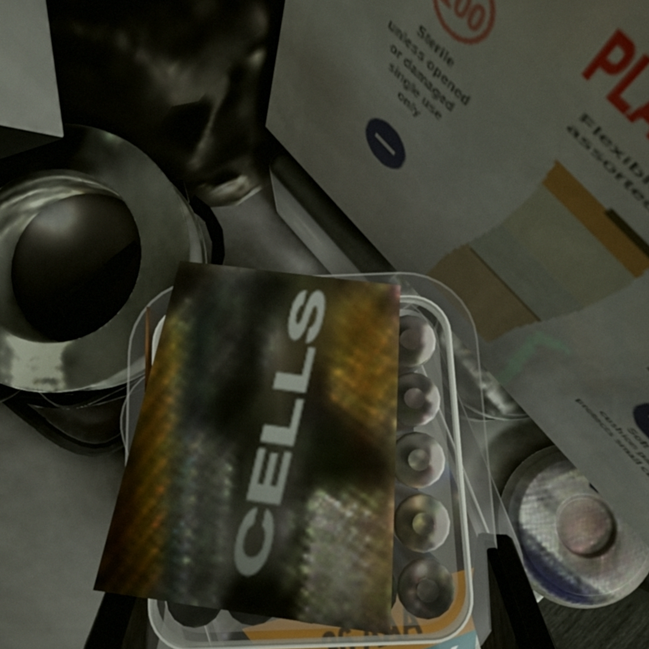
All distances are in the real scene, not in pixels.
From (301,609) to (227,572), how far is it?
14mm

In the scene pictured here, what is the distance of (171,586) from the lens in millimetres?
110

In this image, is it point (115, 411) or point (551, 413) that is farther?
point (115, 411)

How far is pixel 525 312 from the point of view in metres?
0.135

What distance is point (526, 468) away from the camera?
19.8 centimetres

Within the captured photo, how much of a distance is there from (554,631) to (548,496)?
1.511m

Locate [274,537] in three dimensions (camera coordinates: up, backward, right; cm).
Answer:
(-3.7, -11.2, -0.9)

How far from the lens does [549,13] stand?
3.48 inches

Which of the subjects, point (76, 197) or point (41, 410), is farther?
point (41, 410)

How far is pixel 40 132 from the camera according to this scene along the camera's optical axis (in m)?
0.128

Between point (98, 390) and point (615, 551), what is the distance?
0.155m

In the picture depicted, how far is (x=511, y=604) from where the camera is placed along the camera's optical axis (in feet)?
0.363

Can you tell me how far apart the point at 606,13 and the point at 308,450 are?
8.0 centimetres

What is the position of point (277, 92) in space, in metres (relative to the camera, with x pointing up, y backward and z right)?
(0.056, -0.157, -0.012)

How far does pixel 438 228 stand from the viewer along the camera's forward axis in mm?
140

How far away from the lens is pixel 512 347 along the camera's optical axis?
14.7cm

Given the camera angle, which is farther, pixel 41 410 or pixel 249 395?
pixel 41 410
